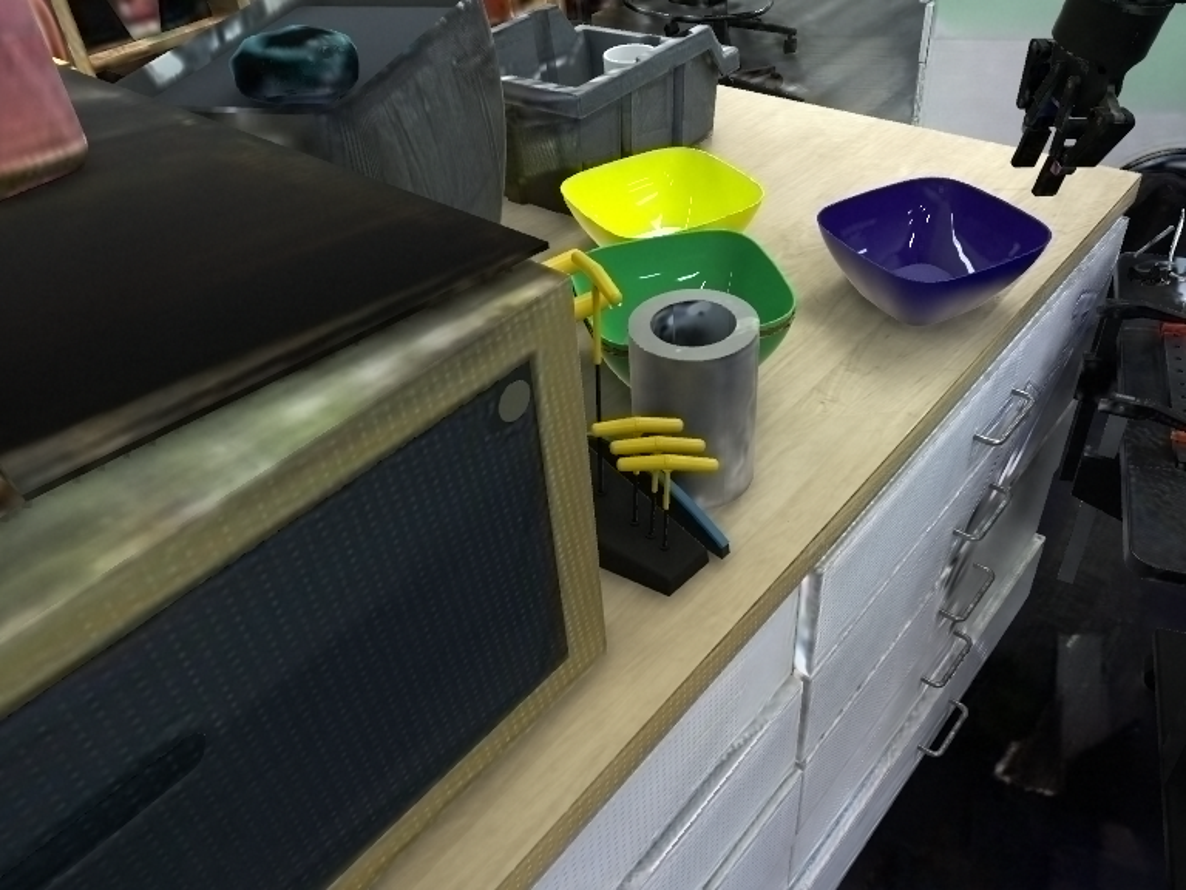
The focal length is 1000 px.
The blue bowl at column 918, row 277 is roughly 20 cm across.
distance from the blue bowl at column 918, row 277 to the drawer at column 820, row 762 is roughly 54 cm
